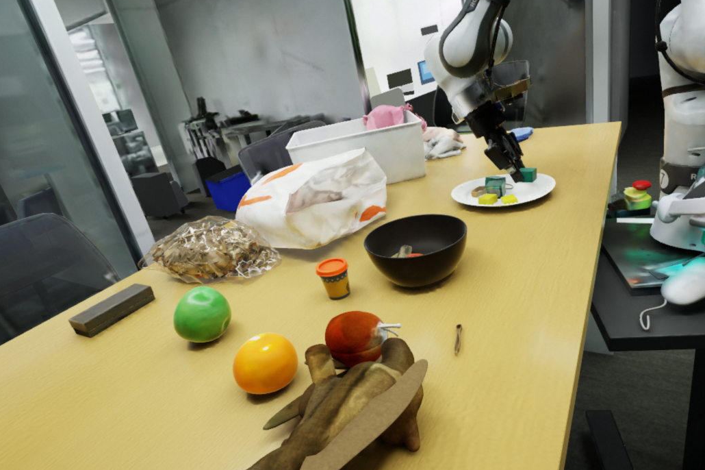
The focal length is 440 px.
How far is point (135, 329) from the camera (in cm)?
73.6
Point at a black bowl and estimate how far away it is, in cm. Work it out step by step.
Location: (445, 257)
Edge pixels: (371, 261), (466, 242)
Span in the image = √((466 - 371)² + (261 - 242)²) = 97 px
True span ≈ 14.8 cm
Distance from the camera = focal length · true span / span in the image = 440 · 14.8 / 97 = 67.1 cm
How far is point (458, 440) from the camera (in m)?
0.41
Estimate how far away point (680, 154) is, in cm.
71.3
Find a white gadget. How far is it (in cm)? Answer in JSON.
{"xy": [682, 288], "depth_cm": 63.1}
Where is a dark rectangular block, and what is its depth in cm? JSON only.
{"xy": [138, 294], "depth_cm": 80.3}
